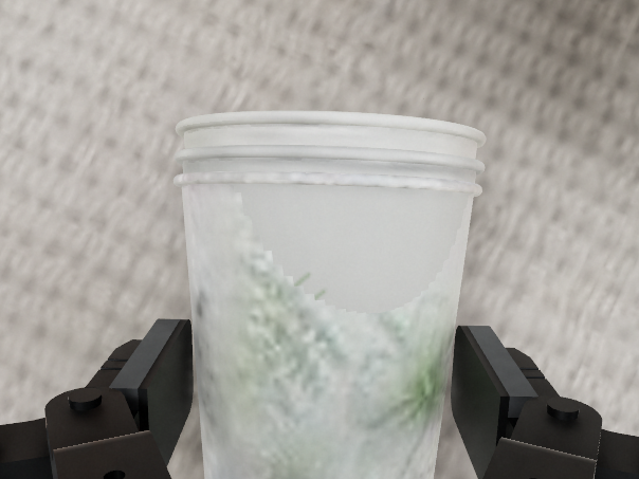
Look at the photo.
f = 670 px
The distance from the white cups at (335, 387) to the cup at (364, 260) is 0.026m.
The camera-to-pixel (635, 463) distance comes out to 0.102m.
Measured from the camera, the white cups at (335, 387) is 0.130m away.
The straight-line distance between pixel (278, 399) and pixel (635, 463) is 0.064m.
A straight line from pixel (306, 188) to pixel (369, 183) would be 0.012m long.
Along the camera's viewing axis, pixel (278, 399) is 0.132m out.
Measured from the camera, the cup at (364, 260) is 0.128m away.
